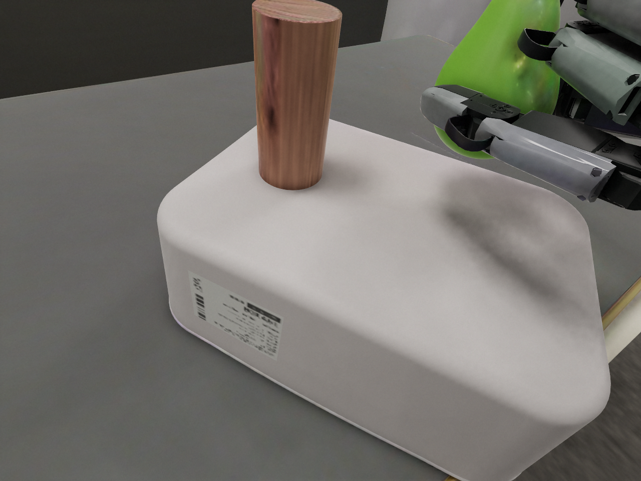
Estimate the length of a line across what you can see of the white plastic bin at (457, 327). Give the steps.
True size ≈ 25.3 cm
Opposite edges: (191, 174), (610, 389)
Size in pixels = sqrt((610 - 191)^2 + (389 - 174)^2) = 471 px
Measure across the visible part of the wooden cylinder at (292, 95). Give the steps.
True size ≈ 4.3 cm
Opposite edges: (255, 95), (332, 95)
Size in pixels = 332 - 255 = 77 px
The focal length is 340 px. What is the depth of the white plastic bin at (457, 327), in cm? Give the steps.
Depth = focal length * true size / size in pixels = 340 * 25.3 / 471 = 18.3 cm
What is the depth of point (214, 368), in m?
0.232
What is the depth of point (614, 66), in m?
0.110
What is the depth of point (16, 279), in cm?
26.4
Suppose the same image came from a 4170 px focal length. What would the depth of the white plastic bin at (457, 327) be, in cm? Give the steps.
Depth = focal length * true size / size in pixels = 4170 * 25.3 / 471 = 224.0 cm
